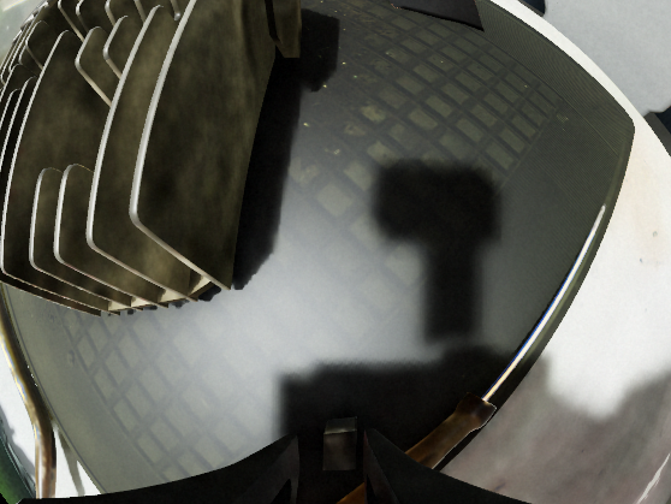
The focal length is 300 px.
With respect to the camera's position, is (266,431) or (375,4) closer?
(266,431)

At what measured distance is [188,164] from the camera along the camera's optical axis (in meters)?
0.068

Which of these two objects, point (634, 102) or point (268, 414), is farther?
point (634, 102)

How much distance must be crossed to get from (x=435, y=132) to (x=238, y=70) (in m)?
0.088

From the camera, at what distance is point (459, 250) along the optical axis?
109mm

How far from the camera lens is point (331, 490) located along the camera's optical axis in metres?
0.092

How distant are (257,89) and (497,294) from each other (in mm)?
131

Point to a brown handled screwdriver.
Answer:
(459,422)

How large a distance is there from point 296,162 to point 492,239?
0.088 meters

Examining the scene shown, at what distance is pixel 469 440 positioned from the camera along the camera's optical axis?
93 mm

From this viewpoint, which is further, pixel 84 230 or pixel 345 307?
pixel 345 307

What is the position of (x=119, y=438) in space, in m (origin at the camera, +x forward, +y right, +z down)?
(0.097, -0.106, 0.092)

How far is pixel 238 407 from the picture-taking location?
0.330ft

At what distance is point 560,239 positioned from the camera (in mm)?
108

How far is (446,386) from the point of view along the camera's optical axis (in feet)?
0.325

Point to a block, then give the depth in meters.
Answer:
(339,430), 0.087 meters

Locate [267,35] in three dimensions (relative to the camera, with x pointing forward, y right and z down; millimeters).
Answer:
(109, -33, -100)

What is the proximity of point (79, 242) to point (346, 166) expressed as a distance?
10.0 cm

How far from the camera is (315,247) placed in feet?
0.368
